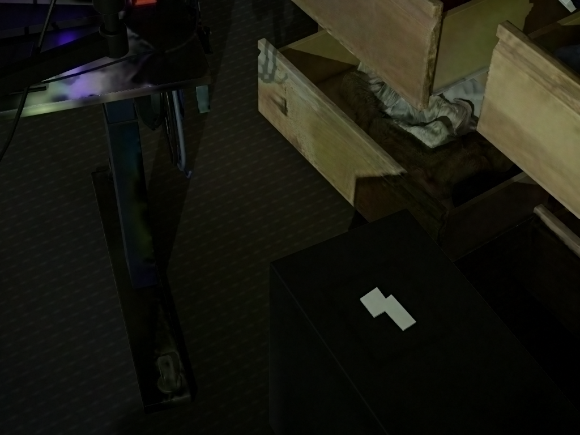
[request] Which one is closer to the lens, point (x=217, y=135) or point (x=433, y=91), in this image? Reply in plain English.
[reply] Point (x=433, y=91), I think.
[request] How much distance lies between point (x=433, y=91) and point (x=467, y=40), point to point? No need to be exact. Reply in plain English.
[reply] Just about 0.1 m.
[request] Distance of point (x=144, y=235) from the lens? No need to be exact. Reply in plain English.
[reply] Estimated at 1.9 m.
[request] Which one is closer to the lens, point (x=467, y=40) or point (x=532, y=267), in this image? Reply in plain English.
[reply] Point (x=467, y=40) is the nearer one.
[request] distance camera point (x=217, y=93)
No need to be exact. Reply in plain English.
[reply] 2.4 m or so.
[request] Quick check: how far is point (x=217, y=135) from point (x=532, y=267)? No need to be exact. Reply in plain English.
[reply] 0.8 m
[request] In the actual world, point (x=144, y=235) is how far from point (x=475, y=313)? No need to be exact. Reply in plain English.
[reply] Straight line: 0.7 m.
